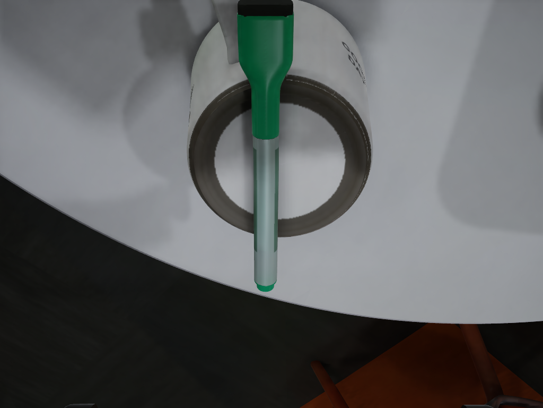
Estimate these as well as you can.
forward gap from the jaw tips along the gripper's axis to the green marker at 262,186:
8.1 centimeters
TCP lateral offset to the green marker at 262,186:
left by 0.5 centimeters
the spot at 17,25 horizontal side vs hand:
left
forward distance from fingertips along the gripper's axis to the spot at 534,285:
18.1 centimeters
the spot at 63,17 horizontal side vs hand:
left
